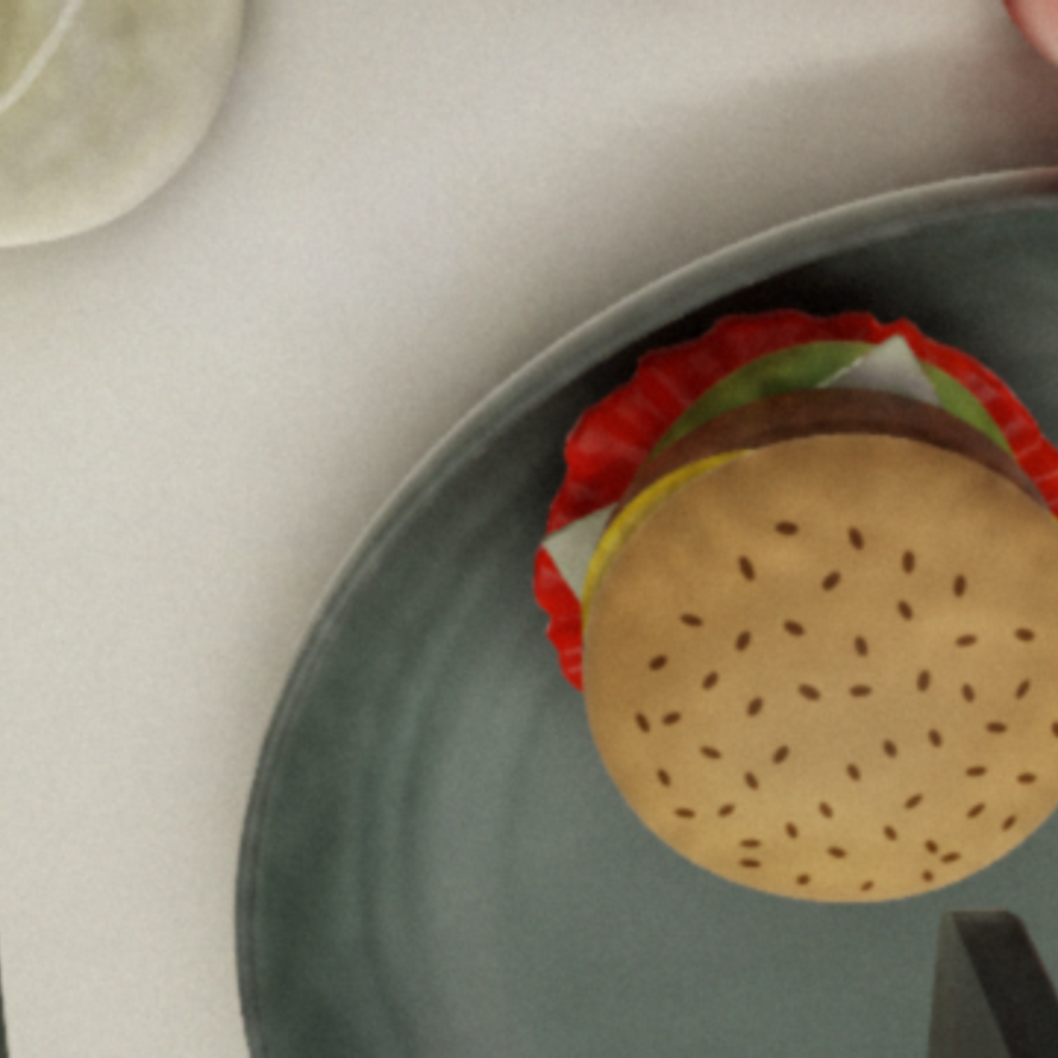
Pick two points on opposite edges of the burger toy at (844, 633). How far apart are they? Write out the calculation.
Actual span ≈ 8.1 cm
Endpoints: (705, 332), (959, 881)
Apparent span = sqrt((959 - 705)^2 + (881 - 332)^2) = 605 px
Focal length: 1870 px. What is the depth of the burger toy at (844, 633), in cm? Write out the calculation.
Depth = focal length * actual span / apparent span = 1870 * 8.1 / 605 = 25.0 cm
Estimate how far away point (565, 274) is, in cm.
28.3
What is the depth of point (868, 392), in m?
0.244
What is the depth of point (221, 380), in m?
0.294
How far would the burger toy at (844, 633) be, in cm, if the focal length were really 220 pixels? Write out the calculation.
Depth = focal length * actual span / apparent span = 220 * 8.1 / 605 = 2.9 cm
